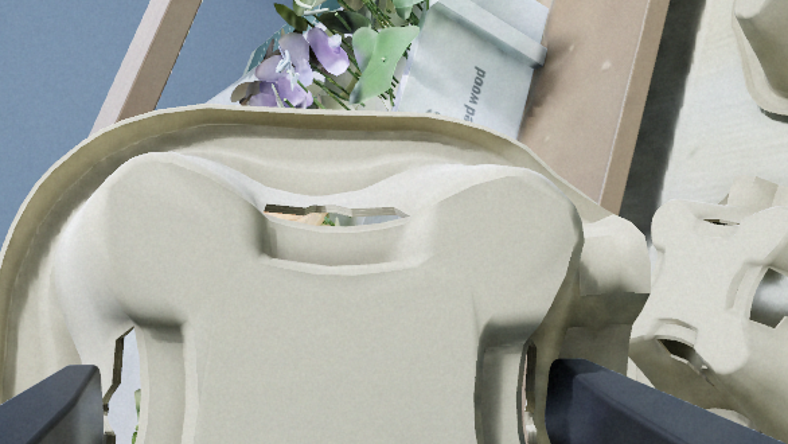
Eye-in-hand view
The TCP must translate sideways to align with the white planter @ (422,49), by 81 mm right.
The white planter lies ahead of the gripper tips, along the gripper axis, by 331 mm.
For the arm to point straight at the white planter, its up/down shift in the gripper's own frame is 13 mm up.
